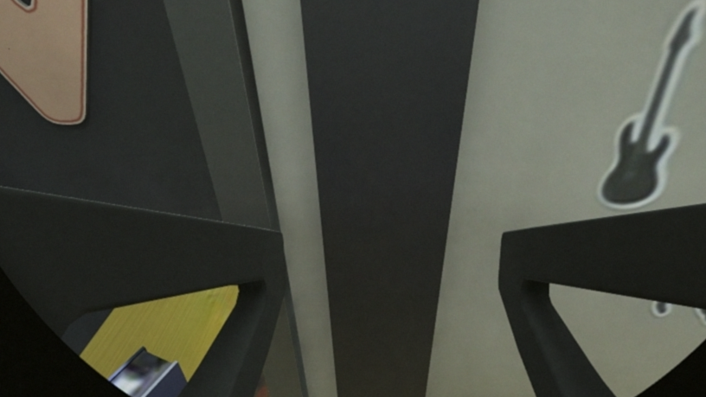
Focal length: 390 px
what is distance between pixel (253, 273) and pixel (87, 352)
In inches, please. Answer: 30.9
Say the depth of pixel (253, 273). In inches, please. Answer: 2.8
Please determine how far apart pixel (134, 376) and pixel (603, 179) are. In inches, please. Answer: 16.3
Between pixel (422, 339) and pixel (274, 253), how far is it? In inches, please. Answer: 2.1
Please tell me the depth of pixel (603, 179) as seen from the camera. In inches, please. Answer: 4.6
